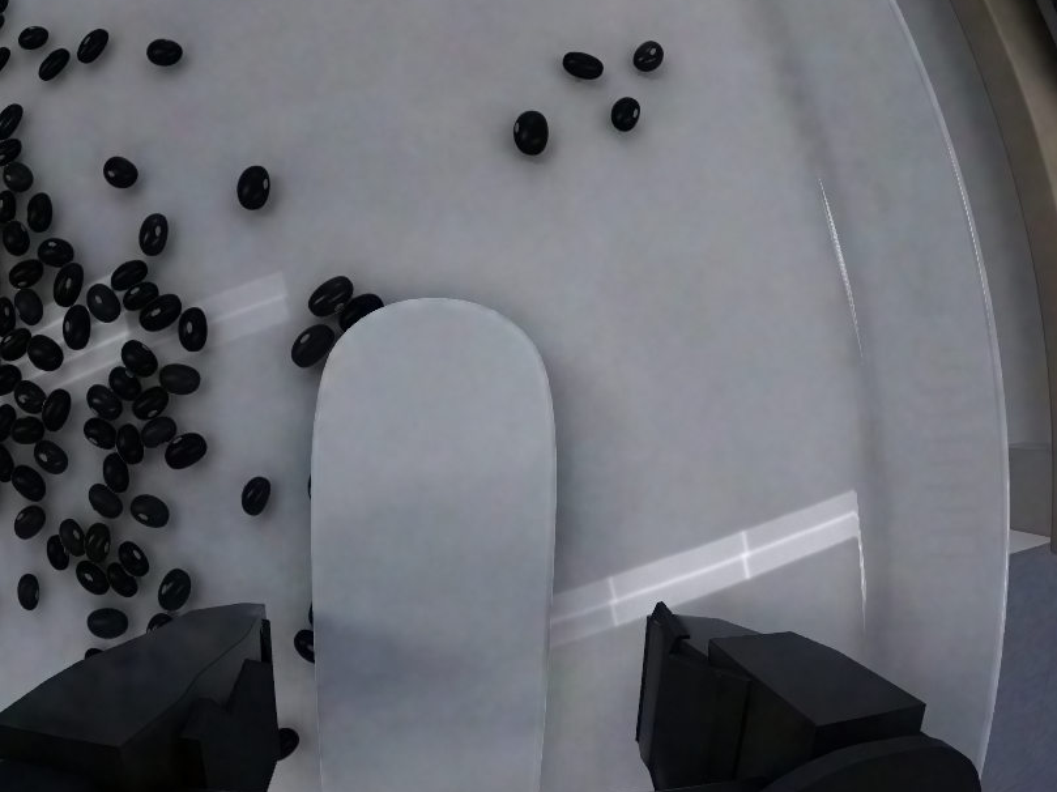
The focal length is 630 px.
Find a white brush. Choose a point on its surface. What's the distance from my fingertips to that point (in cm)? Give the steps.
Where the fingertips would meet: pixel (457, 690), depth: about 8.4 cm
White brush: pixel (391, 712), depth: about 9.1 cm
Forward = object depth - fingertip depth = 9.1 - 8.4 = 0.7 cm
Right of the fingertips: about -1.0 cm
Down from the fingertips: about 0.6 cm
Total distance = sqrt(forward^2 + right^2 + down^2) = sqrt(0.7^2 + (-1.0)^2 + 0.6^2) = 1.4 cm
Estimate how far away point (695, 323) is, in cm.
11.3
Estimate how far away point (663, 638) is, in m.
0.08
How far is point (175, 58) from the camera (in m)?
0.10
